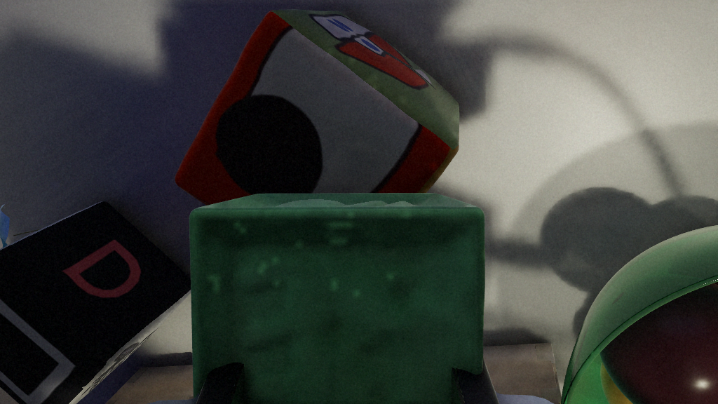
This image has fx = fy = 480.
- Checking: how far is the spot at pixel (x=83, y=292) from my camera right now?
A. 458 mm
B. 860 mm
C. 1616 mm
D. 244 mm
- D. 244 mm
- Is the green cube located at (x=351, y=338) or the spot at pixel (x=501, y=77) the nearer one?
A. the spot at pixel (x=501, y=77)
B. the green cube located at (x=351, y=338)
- B. the green cube located at (x=351, y=338)
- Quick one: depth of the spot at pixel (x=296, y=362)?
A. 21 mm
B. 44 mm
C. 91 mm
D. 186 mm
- C. 91 mm
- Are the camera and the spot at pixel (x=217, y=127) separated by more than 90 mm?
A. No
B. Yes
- B. Yes
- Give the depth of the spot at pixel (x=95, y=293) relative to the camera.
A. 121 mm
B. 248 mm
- B. 248 mm
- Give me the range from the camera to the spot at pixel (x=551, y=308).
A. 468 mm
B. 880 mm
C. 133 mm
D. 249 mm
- D. 249 mm
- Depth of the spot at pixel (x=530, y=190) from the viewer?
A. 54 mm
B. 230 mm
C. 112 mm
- B. 230 mm
